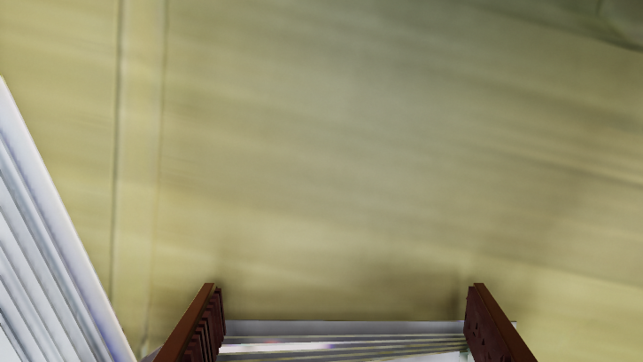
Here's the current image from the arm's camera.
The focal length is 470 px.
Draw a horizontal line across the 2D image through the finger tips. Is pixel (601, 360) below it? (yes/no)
Yes
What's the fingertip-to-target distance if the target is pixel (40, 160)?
Around 124 mm
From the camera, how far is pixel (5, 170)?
Around 169 mm
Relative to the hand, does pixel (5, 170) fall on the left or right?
Left
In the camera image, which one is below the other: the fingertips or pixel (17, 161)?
The fingertips
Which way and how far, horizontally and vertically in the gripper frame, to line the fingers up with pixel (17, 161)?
Left by 118 mm, up by 55 mm
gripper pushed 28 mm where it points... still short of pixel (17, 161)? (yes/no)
No
